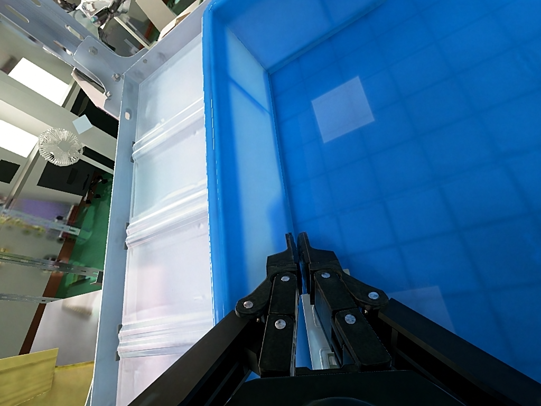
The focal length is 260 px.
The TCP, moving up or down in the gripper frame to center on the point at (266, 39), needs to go 5 inches up.
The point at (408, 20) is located 7 inches from the end effector's fingertips.
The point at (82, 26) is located 16 inches from the end effector's fingertips.
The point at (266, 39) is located 7 inches from the end effector's fingertips.
